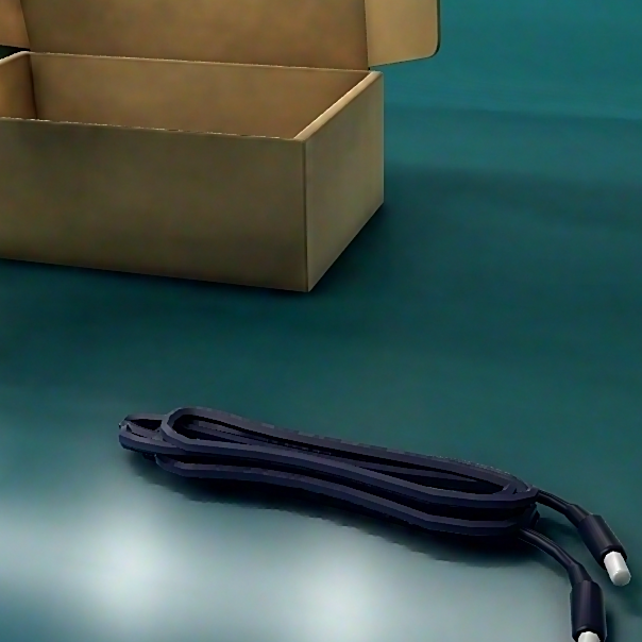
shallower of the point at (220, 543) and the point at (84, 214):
The point at (220, 543).
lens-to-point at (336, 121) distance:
437 mm.
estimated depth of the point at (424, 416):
349 mm.
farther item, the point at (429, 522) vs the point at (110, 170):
The point at (110, 170).
